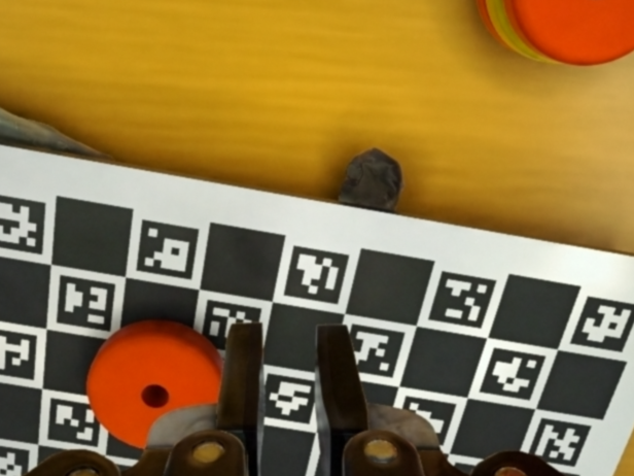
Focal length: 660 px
Is it the case that the spot at <173, 229> lies farther from the camera than the spot at <547, 437>?
no
Would the spot at <325, 111> be more than 40 cm from the camera in this shot?
no
Estimate how far from the lens the spot at <359, 19> is. [centimetres] Number only.
17.5
From the spot at <350, 197>, how far is the spot at <359, 19> in centimetres? Number only.
4.8
I want to know how far the spot at <383, 97> is from the camera. [centimetres] Number only.
18.3
Any idea how far the spot at <173, 229> is from the spot at <383, 97> in centimetres? Number only.
6.8
The spot at <350, 197> is how far from the camera in centimetres? Number only.
17.9
